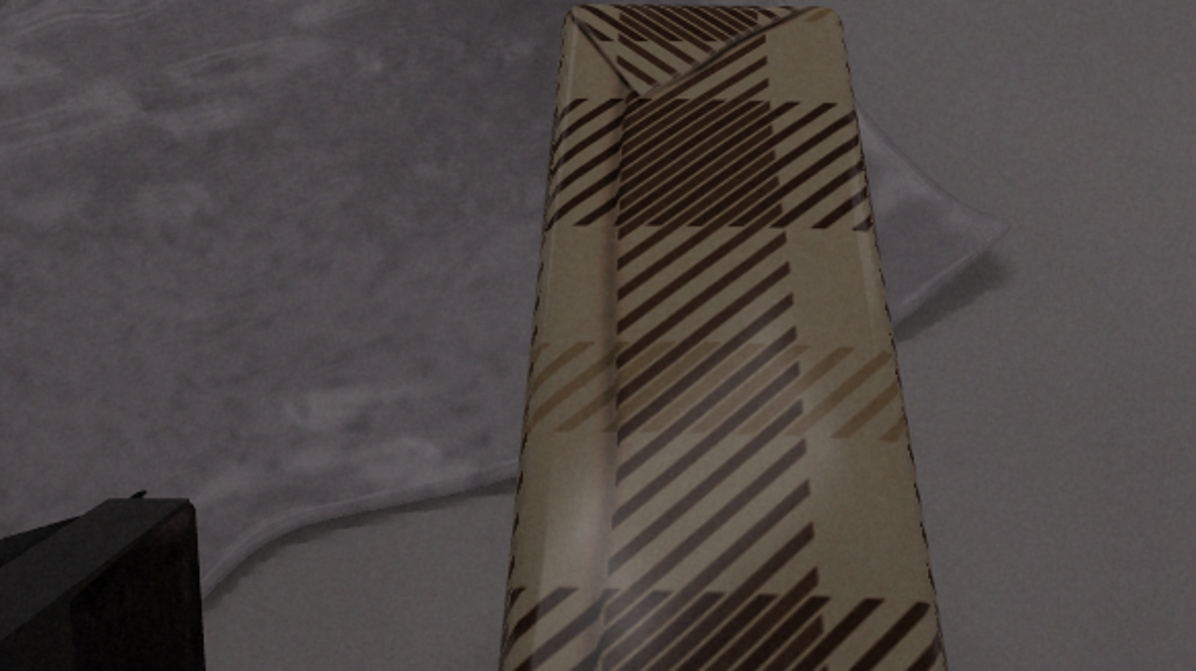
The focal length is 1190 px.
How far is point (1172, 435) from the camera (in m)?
0.219
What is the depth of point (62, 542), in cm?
7.9
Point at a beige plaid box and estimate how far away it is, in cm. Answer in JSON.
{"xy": [717, 233], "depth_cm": 10.7}
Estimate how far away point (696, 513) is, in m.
0.089
